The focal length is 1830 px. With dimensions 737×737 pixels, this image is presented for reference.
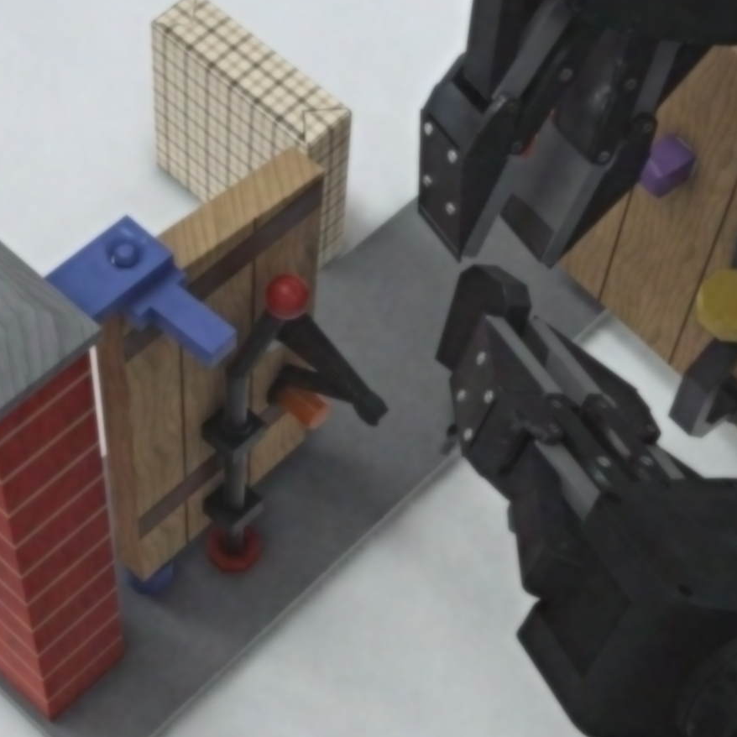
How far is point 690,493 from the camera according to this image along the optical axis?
0.493 m

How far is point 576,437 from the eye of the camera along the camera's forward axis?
521 millimetres

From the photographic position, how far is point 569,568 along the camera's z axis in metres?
0.479

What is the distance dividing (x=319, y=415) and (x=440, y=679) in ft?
0.427

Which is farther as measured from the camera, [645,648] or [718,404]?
[718,404]

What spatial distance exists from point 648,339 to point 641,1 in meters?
0.343

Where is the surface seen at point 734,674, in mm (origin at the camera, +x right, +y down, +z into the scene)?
(92, 77, 460)

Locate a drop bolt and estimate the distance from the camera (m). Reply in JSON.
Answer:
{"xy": [280, 293], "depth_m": 0.642}

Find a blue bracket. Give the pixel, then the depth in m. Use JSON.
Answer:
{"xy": [190, 329], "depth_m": 0.578}

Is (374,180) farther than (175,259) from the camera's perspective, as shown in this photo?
Yes

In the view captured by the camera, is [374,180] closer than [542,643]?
No

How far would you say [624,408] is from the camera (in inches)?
21.41

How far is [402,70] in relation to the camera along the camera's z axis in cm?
95.0

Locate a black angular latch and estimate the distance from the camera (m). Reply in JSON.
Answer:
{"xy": [329, 367], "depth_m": 0.684}

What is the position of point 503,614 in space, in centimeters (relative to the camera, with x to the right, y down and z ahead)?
(5.8, 10.5, 78.7)

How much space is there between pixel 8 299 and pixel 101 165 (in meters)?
0.371

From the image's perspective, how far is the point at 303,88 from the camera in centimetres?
80.5

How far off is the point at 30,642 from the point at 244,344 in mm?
136

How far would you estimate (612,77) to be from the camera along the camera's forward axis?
540 mm

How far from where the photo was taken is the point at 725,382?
79.1cm
